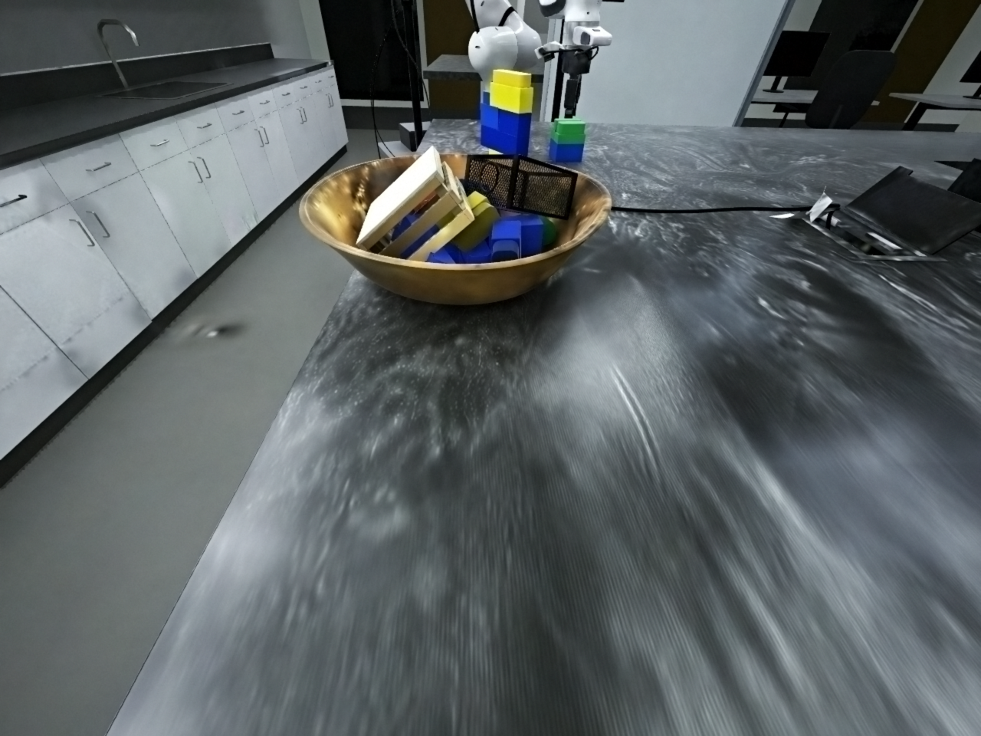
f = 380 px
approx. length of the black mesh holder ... 14.6 centimeters
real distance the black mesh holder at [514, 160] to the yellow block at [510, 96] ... 39.0 centimeters
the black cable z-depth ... 59.6 centimeters
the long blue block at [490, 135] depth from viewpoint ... 80.4 centimeters
